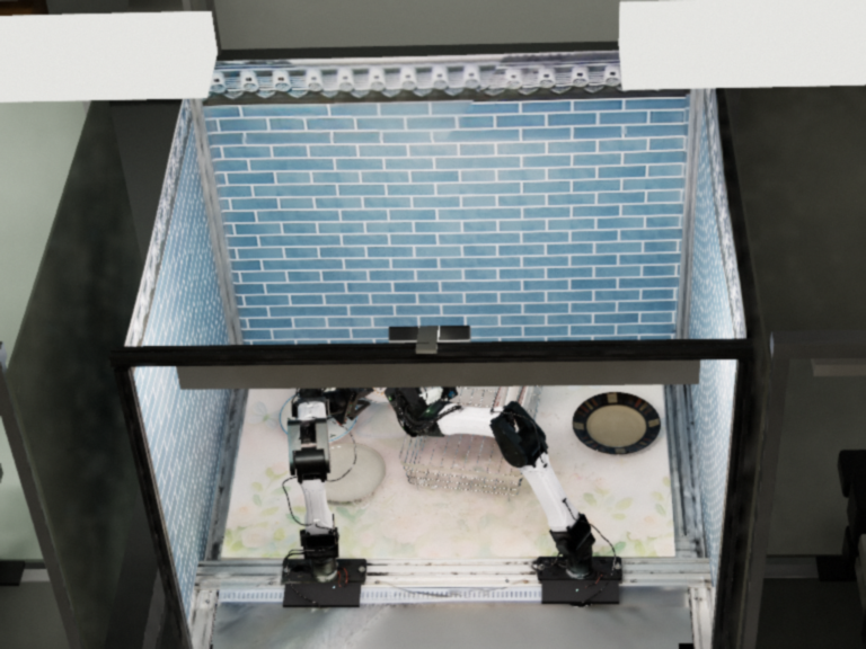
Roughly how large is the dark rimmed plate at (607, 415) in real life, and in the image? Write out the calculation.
Real size ≈ 22.7 cm
Edges: (571, 423), (660, 423)
Size in pixels = 660 - 571 = 89 px
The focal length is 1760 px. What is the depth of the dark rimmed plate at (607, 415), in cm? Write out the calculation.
Distance = focal length × real size / size in pixels = 1760 × 22.7 / 89 = 448.9 cm
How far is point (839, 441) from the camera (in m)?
4.487
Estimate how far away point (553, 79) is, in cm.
420.5
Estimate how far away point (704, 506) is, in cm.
433.0
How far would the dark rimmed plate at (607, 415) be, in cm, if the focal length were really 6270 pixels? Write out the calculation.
Distance = focal length × real size / size in pixels = 6270 × 22.7 / 89 = 1599.2 cm
